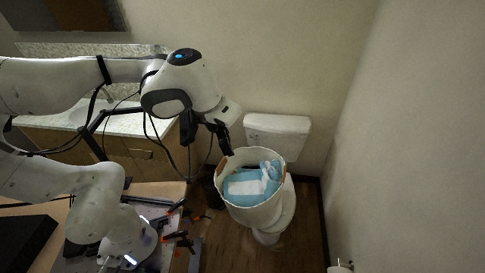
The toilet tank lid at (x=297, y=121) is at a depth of 1.44 m.
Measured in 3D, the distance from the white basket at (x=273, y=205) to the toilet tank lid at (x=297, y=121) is 0.63 m.
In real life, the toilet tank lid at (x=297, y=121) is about 0.48 m long.
